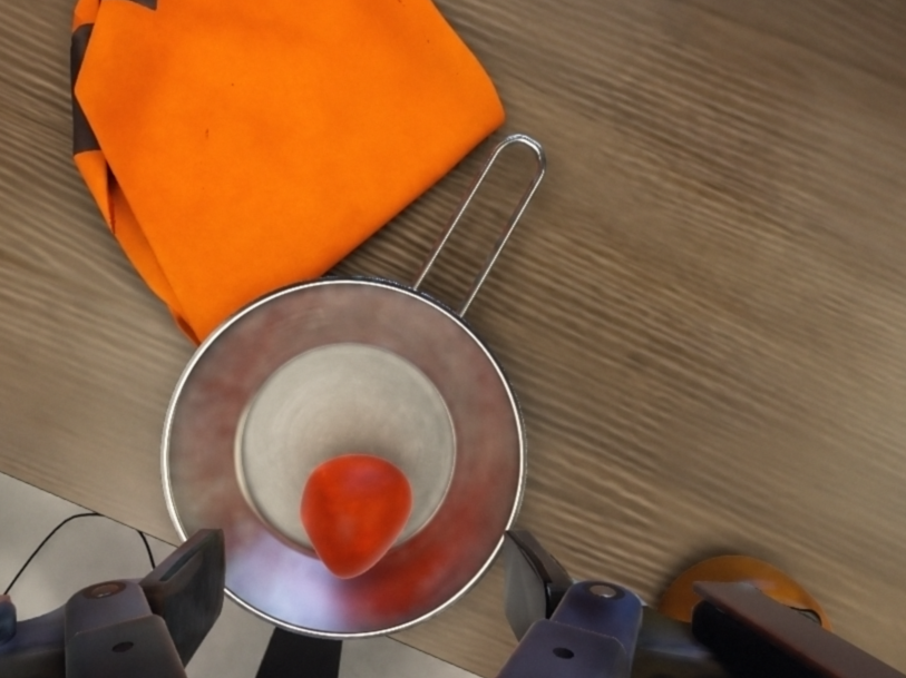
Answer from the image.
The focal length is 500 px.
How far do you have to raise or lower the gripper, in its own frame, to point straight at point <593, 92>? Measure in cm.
Up by 16.6 centimeters
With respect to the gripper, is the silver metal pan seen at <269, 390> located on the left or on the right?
Left
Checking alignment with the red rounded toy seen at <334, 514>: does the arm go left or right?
Left
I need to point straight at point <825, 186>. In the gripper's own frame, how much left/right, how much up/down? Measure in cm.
Right by 18.9 centimeters, up by 12.8 centimeters
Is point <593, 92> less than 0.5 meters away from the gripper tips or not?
Yep
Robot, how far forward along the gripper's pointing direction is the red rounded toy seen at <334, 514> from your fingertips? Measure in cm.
2.9 centimeters
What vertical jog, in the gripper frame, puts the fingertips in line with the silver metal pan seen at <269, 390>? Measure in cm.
Up by 4.4 centimeters
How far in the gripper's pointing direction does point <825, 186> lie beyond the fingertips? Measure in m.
0.071 meters
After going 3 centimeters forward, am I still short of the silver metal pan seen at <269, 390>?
Yep
